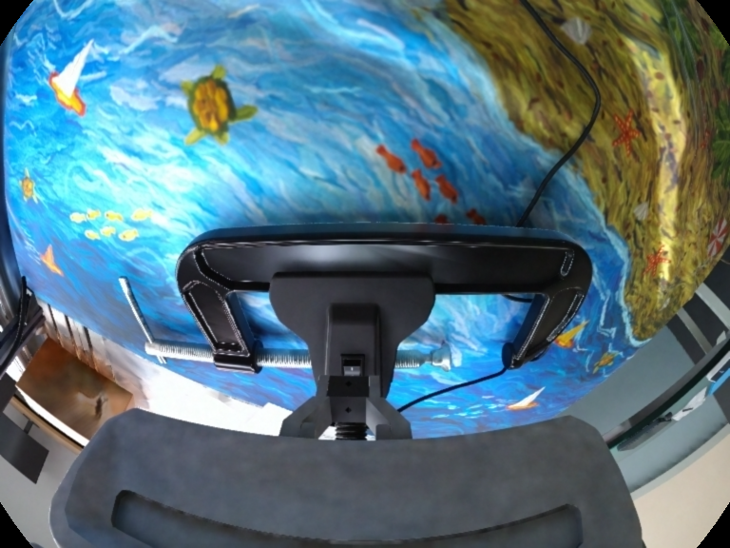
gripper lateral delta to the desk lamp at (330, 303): 0.5 inches to the left
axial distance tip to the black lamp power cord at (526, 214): 2.3 inches
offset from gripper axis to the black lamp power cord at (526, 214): 4.4 inches to the right, 3.1 inches up
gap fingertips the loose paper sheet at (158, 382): 12.8 inches
